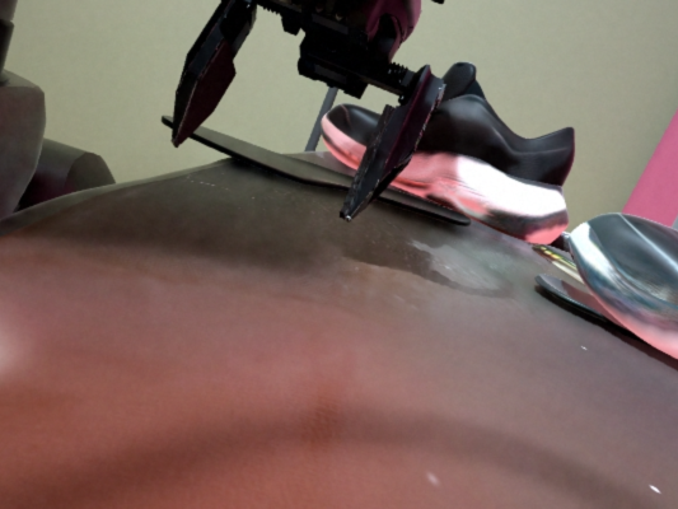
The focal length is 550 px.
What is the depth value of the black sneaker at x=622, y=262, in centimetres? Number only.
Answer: 30.8
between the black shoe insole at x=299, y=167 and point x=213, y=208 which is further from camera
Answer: black shoe insole at x=299, y=167
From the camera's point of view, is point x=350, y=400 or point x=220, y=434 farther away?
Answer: point x=350, y=400
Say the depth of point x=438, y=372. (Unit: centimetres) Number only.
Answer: 16.3
